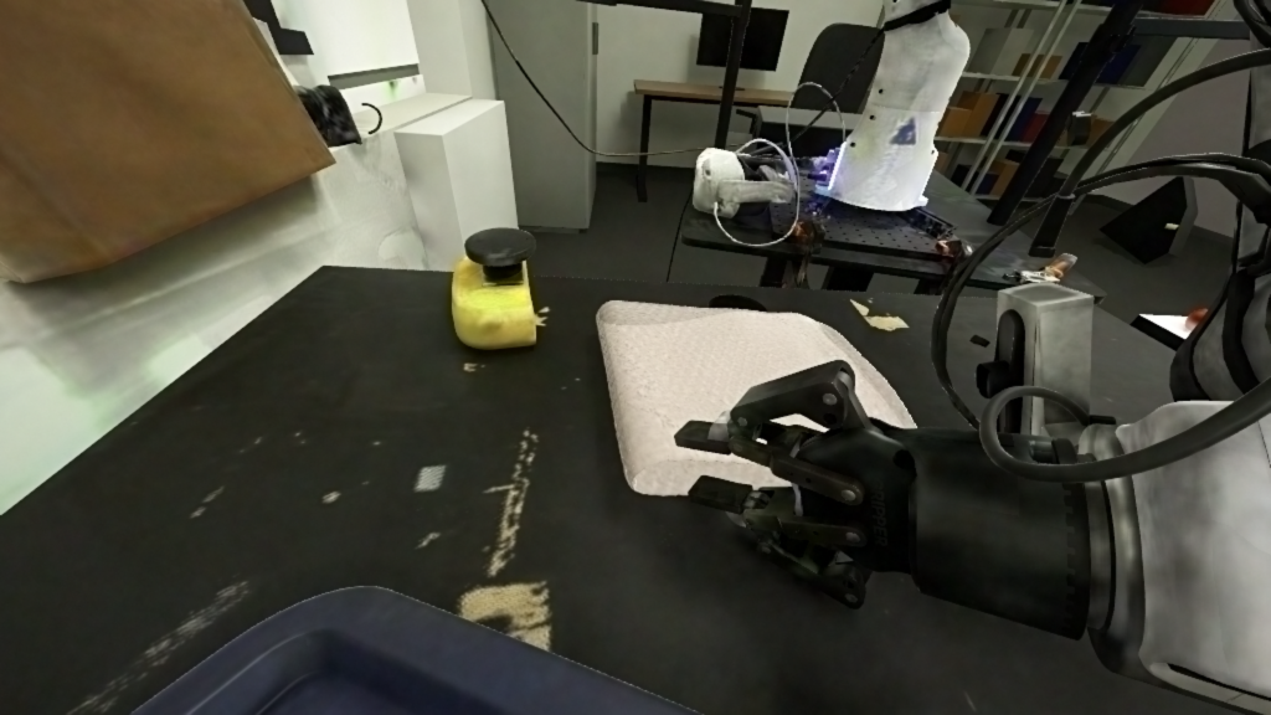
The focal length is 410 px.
Would a ruler show the yellow block at column 502, row 251 as wider than 5 cm? (yes/no) Yes
If I'm looking through this camera, how far away is the yellow block at column 502, row 251? In centimetres, please. 39.7 cm
Estimate the real-world distance between the yellow block at column 502, row 251 and the vr headset at column 740, row 181. In centimetres, please. 44.3 cm
Work out how far the vr headset at column 740, row 181 is from the camera's viewpoint. In centimetres, please. 66.8 cm
